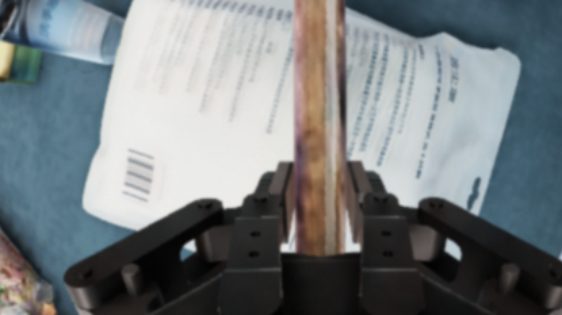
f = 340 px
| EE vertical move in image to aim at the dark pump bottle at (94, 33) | up |
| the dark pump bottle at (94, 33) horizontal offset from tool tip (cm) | left: 17.4 |
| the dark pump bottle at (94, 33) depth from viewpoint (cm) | 22.4 |
